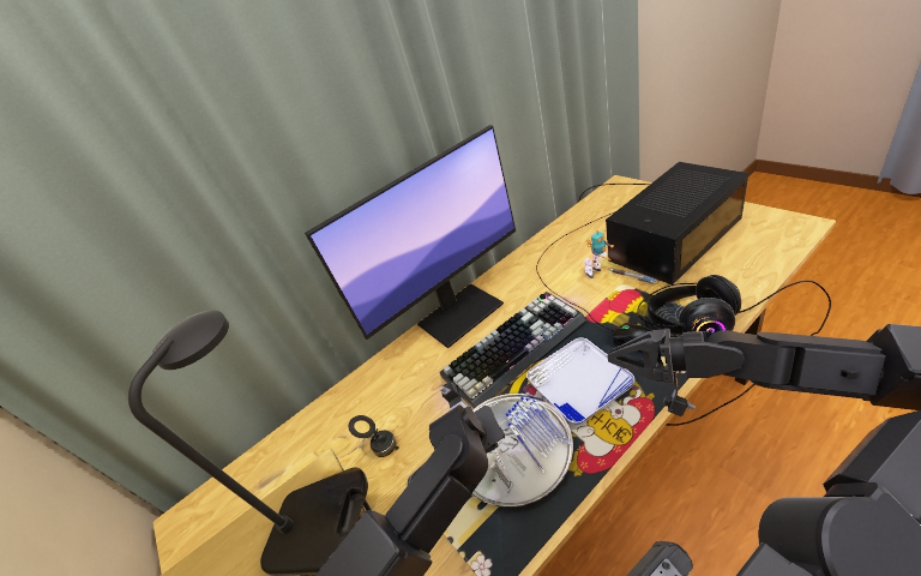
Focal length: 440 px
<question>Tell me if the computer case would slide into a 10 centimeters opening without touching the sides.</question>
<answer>no</answer>
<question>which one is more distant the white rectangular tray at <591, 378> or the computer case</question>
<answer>the computer case</answer>
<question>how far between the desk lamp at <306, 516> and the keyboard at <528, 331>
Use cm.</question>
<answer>64.3 centimeters</answer>
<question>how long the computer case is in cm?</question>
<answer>39.8 centimeters</answer>
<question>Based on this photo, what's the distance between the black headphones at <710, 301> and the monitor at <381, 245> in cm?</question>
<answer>74.9 centimeters</answer>
